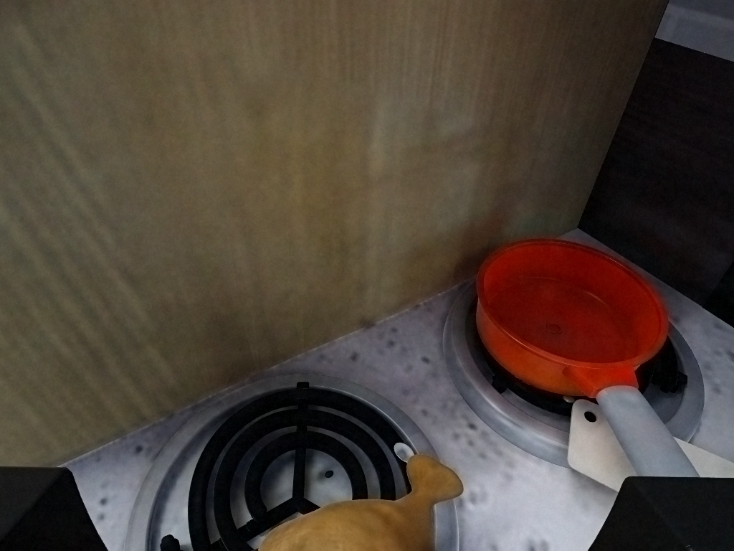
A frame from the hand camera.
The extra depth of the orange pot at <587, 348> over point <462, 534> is 47 millimeters.
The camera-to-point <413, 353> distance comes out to 270 millimeters.
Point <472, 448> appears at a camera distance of 229 millimeters.
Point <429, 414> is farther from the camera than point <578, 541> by 42 millimeters.
